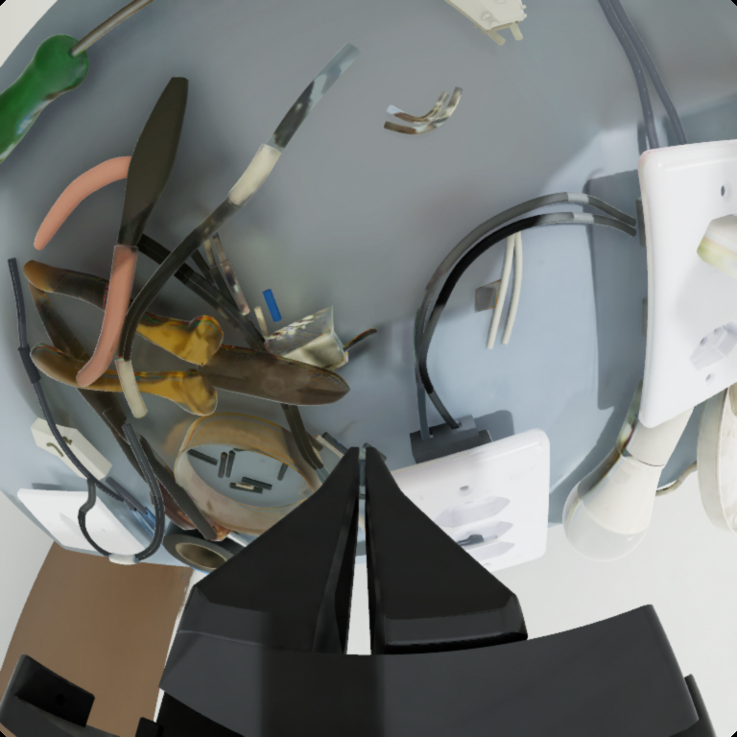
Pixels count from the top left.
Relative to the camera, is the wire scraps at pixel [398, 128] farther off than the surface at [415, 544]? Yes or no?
Yes
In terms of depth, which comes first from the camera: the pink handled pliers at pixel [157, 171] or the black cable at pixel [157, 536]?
The pink handled pliers
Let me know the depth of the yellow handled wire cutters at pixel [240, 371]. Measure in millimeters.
Approx. 128 millimeters
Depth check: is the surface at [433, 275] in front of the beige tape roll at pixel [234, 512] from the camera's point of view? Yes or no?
Yes
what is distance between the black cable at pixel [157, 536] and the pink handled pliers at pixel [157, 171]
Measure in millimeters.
Approx. 157 millimeters
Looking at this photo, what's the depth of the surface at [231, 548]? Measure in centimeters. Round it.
Approx. 21 centimeters
